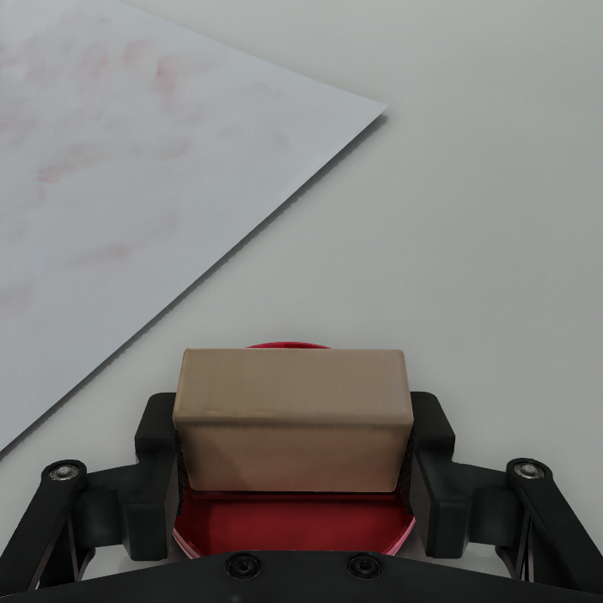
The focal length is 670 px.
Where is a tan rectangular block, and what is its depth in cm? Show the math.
Position in the image: (323, 453)
Edges: (174, 423), (413, 423)
Span in pixels = 413 - 174 = 239 px
Actual span ≈ 4.5 cm
Depth = focal length · actual span / span in pixels = 670 · 4.5 / 239 = 12.6 cm
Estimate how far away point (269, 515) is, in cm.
14.8
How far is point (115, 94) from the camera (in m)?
0.266
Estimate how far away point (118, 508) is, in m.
0.117
